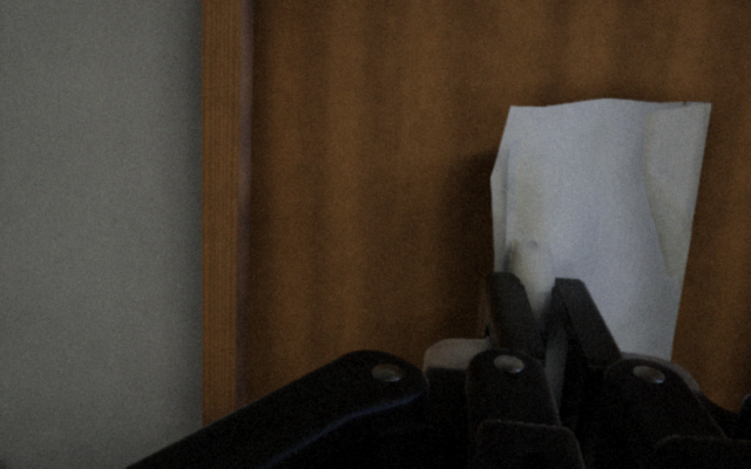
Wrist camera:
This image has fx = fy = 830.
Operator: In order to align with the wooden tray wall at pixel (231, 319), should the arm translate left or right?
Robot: Left.
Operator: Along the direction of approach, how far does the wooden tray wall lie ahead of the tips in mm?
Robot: 20 mm.
